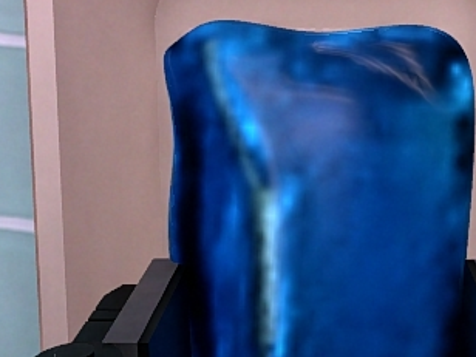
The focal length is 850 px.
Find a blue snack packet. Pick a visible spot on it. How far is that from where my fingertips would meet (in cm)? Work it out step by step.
Where the fingertips would meet: pixel (328, 315), depth ~ 15.5 cm
Blue snack packet: pixel (326, 170), depth ~ 14.3 cm
Forward = object depth - fingertip depth = 14.3 - 15.5 = -1.2 cm
Right of the fingertips ~ 0.0 cm
Down from the fingertips ~ -2.6 cm
Total distance = sqrt(forward**2 + right**2 + down**2) = sqrt((-1.2)**2 + 0.0**2 + (-2.6)**2) = 2.9 cm
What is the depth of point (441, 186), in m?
0.147
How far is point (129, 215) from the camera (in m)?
0.200
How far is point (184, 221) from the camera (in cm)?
14.6
